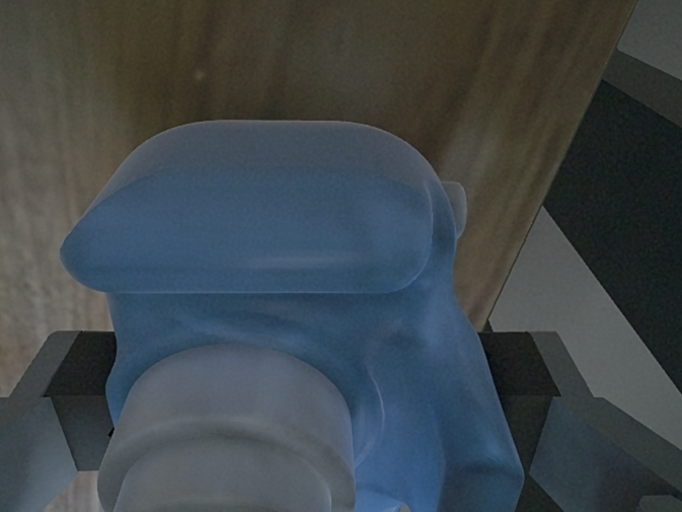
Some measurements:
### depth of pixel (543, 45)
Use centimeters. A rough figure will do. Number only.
11

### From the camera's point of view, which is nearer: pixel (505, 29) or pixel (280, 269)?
pixel (280, 269)

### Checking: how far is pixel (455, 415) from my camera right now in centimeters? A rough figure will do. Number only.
7

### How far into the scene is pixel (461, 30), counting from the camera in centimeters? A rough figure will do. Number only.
11

